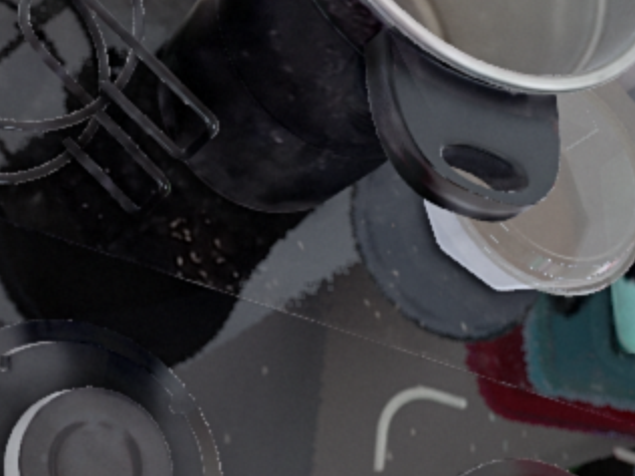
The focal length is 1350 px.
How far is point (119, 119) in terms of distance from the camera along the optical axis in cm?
64.9

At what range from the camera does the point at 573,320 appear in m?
0.748

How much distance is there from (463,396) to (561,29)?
0.625ft

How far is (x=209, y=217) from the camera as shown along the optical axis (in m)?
0.655

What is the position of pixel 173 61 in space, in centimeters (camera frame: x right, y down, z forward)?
(-6.8, -8.4, 64.2)

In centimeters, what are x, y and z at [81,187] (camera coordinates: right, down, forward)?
(-11.0, -2.4, 62.5)

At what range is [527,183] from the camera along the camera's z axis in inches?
19.34

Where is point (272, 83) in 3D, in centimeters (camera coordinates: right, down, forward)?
(-1.9, -6.4, 57.1)

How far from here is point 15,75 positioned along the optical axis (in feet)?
2.061

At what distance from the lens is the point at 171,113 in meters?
0.646

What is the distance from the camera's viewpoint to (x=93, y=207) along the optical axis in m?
0.624

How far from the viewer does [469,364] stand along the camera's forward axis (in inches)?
27.62

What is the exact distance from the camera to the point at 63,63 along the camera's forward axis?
644 millimetres
